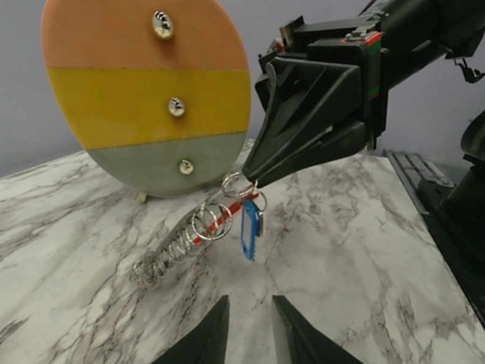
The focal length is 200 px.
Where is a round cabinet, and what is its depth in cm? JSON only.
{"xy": [181, 58], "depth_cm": 22.6}
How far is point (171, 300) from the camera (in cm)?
18.5
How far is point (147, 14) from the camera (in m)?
0.195
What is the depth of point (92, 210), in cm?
29.2
